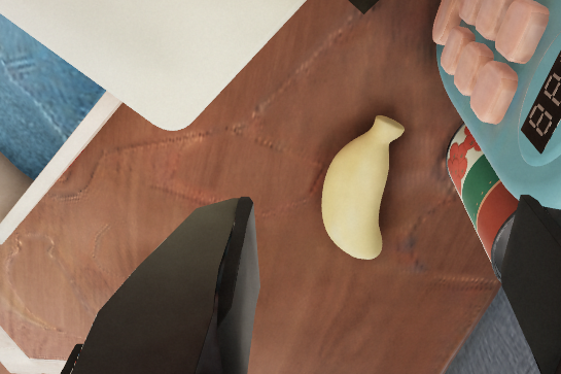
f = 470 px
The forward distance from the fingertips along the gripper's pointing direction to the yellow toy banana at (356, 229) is 0.136 m.
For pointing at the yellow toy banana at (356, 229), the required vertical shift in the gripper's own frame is down.
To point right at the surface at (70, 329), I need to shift 0.196 m to the left and 0.219 m down.
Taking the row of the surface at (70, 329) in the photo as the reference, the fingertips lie above it.
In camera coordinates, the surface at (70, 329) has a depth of 0.349 m.
